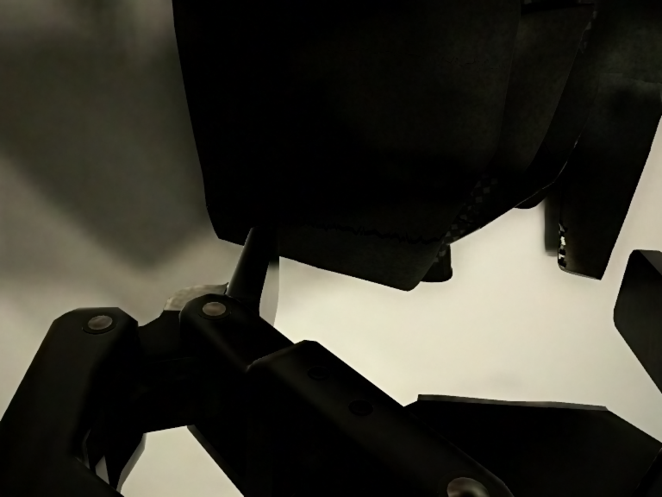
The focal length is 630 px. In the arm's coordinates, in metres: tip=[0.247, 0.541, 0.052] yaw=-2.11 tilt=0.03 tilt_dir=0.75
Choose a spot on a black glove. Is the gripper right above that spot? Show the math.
Black glove: pixel (249, 132)
Spot straight below the gripper: (428, 192)
Gap right in the picture ≈ -0.062 m
Gap up in the picture ≈ 0.013 m
Picture right, in the arm's axes = (cos(yaw), sin(yaw)) = (cos(-2.11), sin(-2.11)) = (-0.513, -0.858)
Picture up, in the arm's axes = (-sin(yaw), cos(yaw)) = (0.858, -0.513)
Move = gap right × picture right + gap up × picture up = -0.062 × (-0.513, -0.858) + 0.013 × (0.858, -0.513) = (0.043, 0.047) m
New position = tip + move = (0.247, 0.541) + (0.043, 0.047) = (0.290, 0.588) m
Distance to move = √(0.043² + 0.047²) = 0.064 m
Lined up (within 0.02 m)? 0.064 ≥ 0.02, so no
